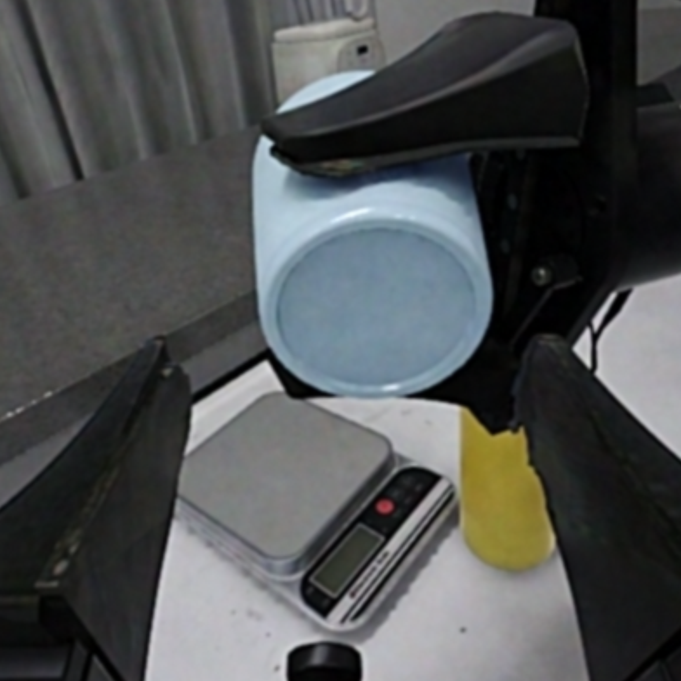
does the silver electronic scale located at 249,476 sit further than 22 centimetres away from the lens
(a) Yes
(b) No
(a)
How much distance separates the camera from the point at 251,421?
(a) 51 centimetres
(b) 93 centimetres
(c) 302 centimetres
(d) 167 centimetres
(a)
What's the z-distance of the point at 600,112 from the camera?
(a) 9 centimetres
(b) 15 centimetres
(b)
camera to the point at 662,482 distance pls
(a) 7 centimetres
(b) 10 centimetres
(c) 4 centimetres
(b)
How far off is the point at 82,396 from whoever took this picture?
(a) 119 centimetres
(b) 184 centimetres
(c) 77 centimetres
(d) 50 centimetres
(d)
